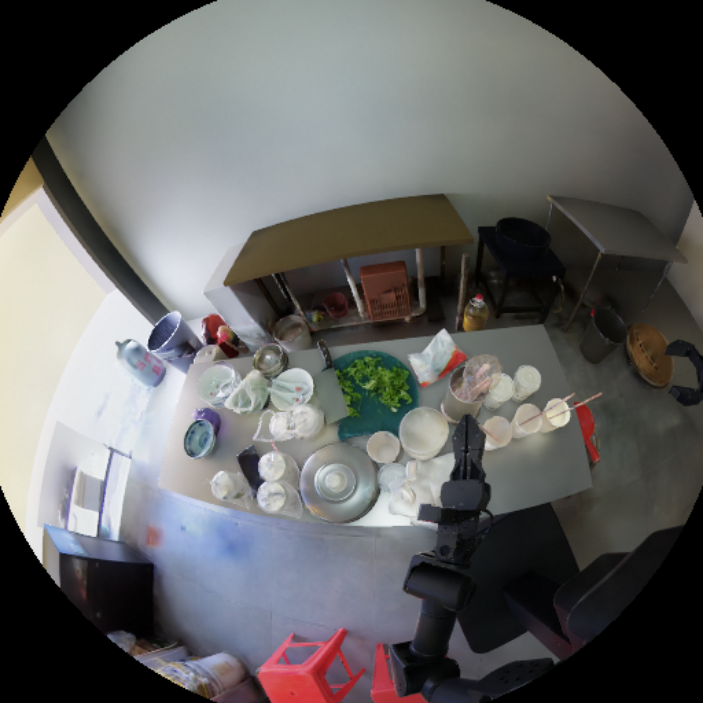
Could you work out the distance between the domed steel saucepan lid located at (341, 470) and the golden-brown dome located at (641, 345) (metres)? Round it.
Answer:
About 2.21 m
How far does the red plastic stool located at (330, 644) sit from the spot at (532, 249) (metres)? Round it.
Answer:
About 2.33 m
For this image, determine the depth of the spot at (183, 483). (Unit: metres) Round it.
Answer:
About 0.73 m
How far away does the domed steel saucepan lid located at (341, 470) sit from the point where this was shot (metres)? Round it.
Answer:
About 0.64 m
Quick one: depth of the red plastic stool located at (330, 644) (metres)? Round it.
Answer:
About 0.66 m
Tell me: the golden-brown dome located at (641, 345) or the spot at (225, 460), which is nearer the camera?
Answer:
The spot at (225, 460)
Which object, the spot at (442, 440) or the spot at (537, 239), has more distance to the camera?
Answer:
The spot at (537, 239)
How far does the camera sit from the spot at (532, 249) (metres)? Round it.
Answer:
About 1.14 m
